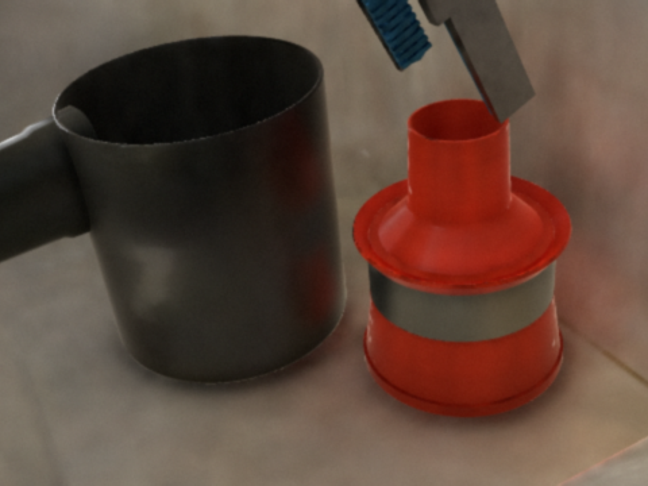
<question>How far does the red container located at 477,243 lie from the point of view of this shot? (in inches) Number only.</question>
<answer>15.2</answer>
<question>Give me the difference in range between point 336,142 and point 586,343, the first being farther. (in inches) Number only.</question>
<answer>6.9</answer>
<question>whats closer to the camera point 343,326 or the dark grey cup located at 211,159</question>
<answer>dark grey cup located at 211,159</answer>
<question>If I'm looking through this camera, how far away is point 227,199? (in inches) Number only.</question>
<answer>15.4</answer>
